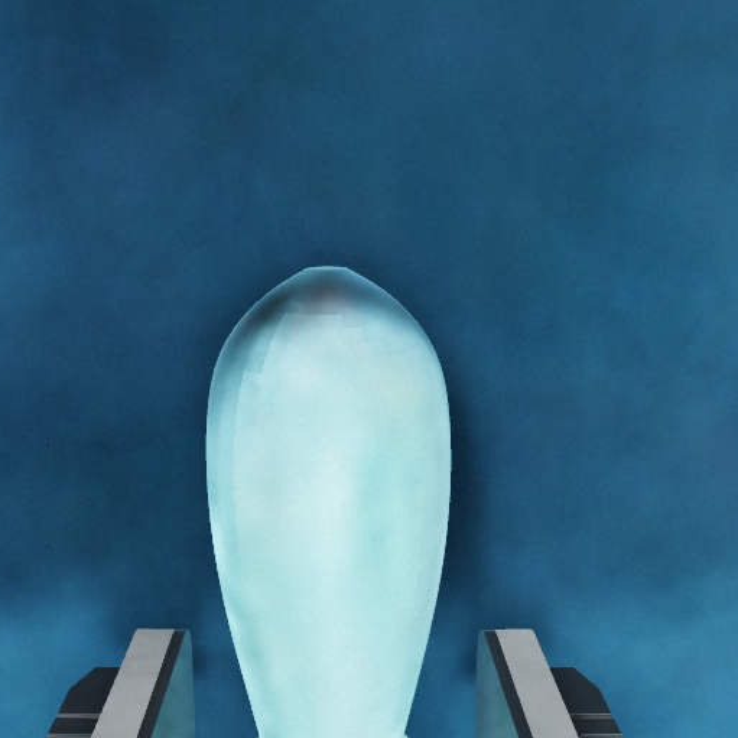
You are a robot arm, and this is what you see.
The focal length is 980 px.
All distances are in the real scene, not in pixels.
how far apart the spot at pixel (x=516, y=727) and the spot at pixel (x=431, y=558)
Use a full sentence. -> The segment joining the spot at pixel (x=516, y=727) and the spot at pixel (x=431, y=558) has a length of 2.1 cm.
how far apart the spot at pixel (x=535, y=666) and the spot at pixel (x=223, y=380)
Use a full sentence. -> The segment joining the spot at pixel (x=535, y=666) and the spot at pixel (x=223, y=380) has a length of 5.2 cm.
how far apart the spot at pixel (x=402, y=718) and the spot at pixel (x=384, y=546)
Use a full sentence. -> The segment joining the spot at pixel (x=402, y=718) and the spot at pixel (x=384, y=546) has a length of 2.8 cm.
